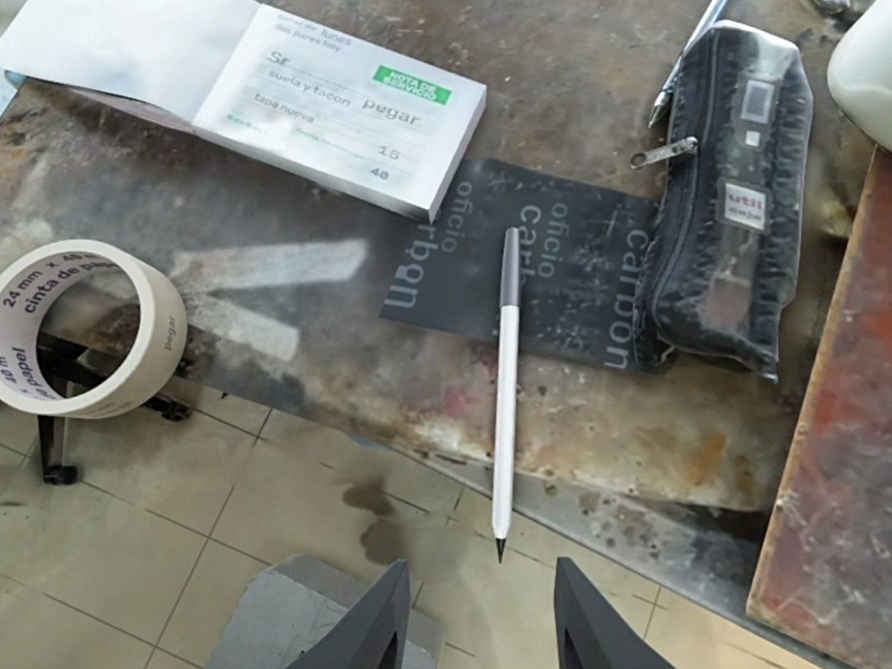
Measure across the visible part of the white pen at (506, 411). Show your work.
Physical size: about 13.8 cm
Opposite edges: (499, 563), (511, 306)
Size in the image = sqrt((511 - 499)^2 + (563 - 306)^2) = 257 px
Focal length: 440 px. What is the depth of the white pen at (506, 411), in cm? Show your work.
Distance from the camera = focal length * physical size / size in the image = 440 * 13.8 / 257 = 23.6 cm
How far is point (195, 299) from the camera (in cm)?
26.2
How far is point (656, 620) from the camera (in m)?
1.263
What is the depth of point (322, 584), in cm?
111.2
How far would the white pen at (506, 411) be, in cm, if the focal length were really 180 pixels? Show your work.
Distance from the camera = focal length * physical size / size in the image = 180 * 13.8 / 257 = 9.7 cm
